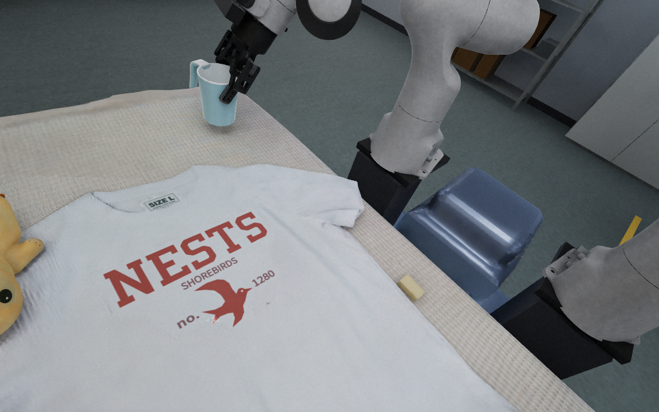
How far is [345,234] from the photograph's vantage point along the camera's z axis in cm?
58.8

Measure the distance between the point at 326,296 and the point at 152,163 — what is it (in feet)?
1.350

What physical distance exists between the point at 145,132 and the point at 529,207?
2.903 feet

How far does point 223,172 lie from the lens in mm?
624

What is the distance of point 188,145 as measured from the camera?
65.5 cm

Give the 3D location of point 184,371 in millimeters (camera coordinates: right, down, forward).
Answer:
(-176, 201, 382)

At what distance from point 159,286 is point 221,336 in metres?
0.115

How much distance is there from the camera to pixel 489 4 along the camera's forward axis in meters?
0.517

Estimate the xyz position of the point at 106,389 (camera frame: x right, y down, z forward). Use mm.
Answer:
(-250, 205, 352)

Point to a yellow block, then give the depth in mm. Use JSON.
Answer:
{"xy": [416, 289], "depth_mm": 535}

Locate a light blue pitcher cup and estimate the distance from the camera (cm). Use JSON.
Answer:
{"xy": [213, 109], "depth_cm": 64.4}

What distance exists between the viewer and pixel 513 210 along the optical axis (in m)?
0.732

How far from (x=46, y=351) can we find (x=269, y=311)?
0.845 ft

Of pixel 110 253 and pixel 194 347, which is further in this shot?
pixel 110 253

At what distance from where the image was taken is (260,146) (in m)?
0.711

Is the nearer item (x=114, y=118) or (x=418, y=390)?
(x=418, y=390)

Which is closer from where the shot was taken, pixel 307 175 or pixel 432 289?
pixel 432 289

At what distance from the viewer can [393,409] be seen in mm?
411

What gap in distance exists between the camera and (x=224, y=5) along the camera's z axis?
51.9 cm
